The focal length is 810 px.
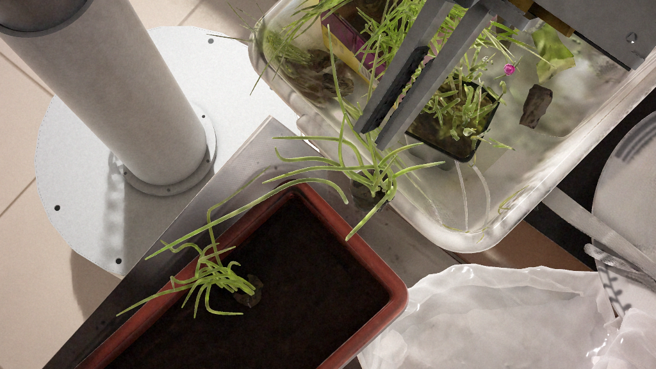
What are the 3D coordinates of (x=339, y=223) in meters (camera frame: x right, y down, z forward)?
(0.010, 0.031, 0.646)

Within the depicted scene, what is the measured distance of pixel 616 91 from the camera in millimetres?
689

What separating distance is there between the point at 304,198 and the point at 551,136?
0.752 feet

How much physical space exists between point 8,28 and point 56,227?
24.68 inches

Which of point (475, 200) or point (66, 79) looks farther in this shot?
point (66, 79)

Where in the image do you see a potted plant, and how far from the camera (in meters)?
(453, 129), 0.609 meters

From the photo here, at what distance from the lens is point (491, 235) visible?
2.018 feet

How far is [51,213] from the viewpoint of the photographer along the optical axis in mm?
1499

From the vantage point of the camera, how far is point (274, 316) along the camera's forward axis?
2.131 ft

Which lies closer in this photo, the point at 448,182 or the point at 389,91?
the point at 389,91

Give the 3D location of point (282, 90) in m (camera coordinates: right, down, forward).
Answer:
(-0.037, -0.078, 0.668)

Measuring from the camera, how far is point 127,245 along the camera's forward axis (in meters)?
1.472

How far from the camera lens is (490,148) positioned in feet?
2.337

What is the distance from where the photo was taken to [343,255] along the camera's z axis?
65.9 centimetres

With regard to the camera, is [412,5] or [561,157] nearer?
[561,157]

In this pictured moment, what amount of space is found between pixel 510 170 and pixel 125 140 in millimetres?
732

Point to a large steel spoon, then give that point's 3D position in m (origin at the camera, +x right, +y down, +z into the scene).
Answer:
(562, 209), at (0.190, 0.021, 0.655)

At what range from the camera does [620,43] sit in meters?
0.342

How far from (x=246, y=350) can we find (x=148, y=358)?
79 millimetres

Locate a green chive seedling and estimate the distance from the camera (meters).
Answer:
[364, 194], 0.525 meters
